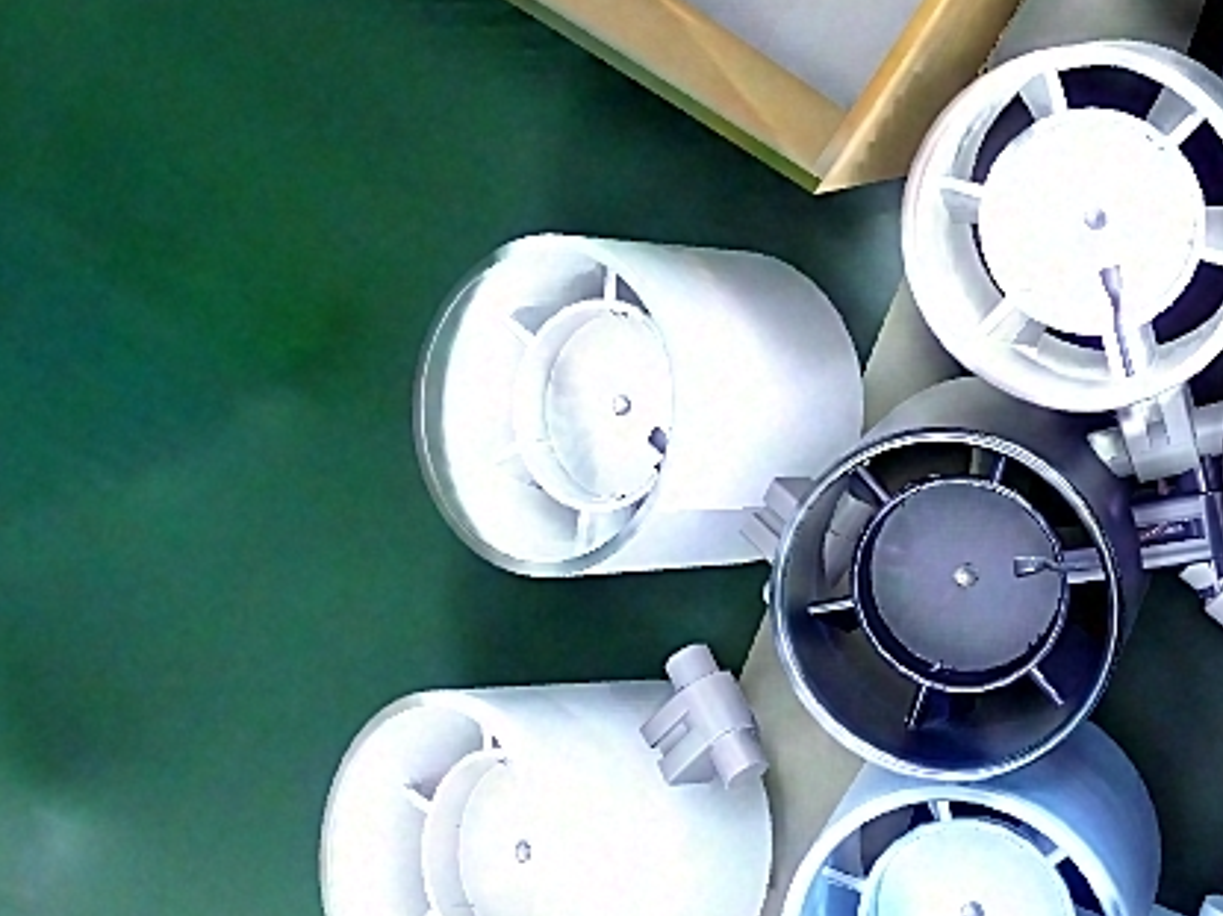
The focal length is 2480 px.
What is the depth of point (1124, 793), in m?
0.42
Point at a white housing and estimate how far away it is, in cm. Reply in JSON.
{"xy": [688, 419], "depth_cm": 39.3}
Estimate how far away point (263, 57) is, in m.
0.47
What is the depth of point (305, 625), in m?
0.48
